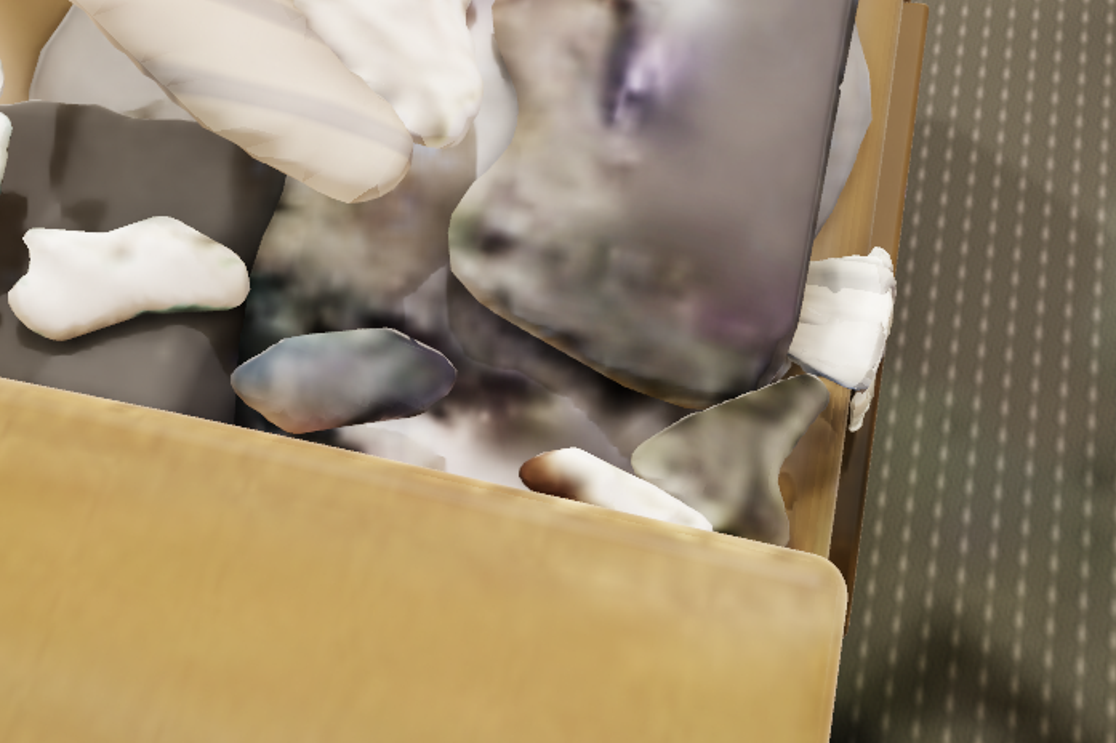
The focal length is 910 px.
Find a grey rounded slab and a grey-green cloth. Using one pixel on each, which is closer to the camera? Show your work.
Grey rounded slab: at (671, 213), depth: about 44.6 cm
Grey-green cloth: at (727, 453), depth: about 38.7 cm
Comparison: 38.7 < 44.6
Answer: grey-green cloth
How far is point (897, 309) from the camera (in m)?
0.938
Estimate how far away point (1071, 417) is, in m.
0.864
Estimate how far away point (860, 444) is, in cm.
63.5
